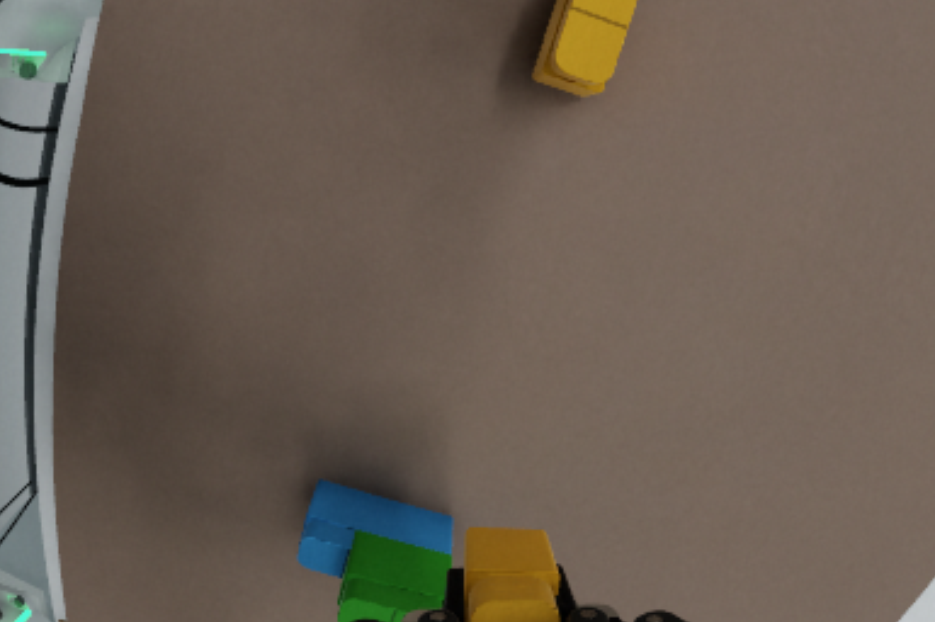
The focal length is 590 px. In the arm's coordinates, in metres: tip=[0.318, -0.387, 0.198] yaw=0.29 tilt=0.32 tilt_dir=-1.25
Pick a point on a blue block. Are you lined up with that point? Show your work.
Blue block: at (411, 528)
Going straight down, the gripper lands at: (488, 394)
Error right in the picture: about -0.047 m
Error up in the picture: about -0.082 m
Picture right, in the arm's axes = (cos(yaw), sin(yaw)) = (cos(0.29), sin(0.29)) = (0.958, 0.286)
Picture up, in the arm's axes = (-sin(yaw), cos(yaw)) = (-0.286, 0.958)
Move = error right * picture right + error up * picture up = -0.047 * (0.958, 0.286) + (-0.082) * (-0.286, 0.958) = (-0.022, -0.092) m
Target = tip + move = (0.318, -0.387) + (-0.022, -0.092) = (0.296, -0.479) m
Length of the move = sqrt((-0.022)^2 + (-0.092)^2) = 0.095 m
Lined up (within 0.02 m)? 0.095 >= 0.02, so no
